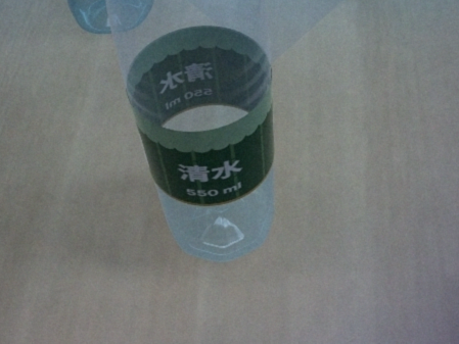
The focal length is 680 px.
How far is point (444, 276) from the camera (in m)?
0.360
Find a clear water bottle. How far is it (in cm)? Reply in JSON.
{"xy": [227, 176], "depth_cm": 30.6}
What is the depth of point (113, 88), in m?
0.467
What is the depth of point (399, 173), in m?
0.403
